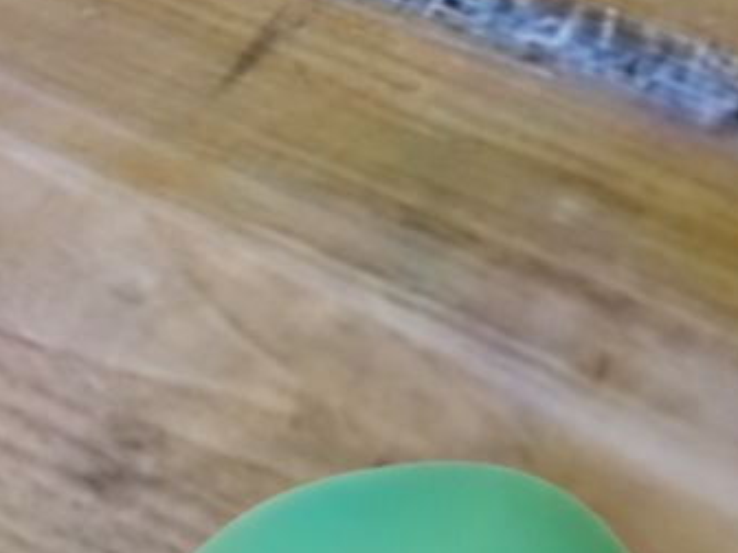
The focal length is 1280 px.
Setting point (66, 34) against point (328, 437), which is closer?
point (328, 437)

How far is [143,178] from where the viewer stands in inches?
10.01

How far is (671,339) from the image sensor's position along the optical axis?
22.8cm

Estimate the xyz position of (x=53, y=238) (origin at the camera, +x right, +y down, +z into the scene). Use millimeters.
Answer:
(-59, -7, 248)

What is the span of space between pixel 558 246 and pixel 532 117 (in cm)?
3.2

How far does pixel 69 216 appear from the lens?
25.0 centimetres

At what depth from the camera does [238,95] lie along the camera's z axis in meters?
0.264

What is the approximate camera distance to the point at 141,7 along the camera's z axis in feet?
0.915

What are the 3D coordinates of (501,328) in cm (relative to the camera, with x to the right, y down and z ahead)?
(2.4, 0.9, 23.2)

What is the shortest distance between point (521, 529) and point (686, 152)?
0.128 metres

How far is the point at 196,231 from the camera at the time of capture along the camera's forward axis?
247 millimetres

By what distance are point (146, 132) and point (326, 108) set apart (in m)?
0.036

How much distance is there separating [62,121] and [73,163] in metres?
0.011

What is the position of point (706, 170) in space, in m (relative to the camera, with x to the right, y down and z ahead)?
(0.067, -0.021, 0.248)

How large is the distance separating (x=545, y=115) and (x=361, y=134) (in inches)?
1.48

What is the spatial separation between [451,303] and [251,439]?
0.044 meters

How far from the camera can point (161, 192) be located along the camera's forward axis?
25.2 cm

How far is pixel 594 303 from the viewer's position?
9.18 inches

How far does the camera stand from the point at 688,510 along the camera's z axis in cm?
21.1
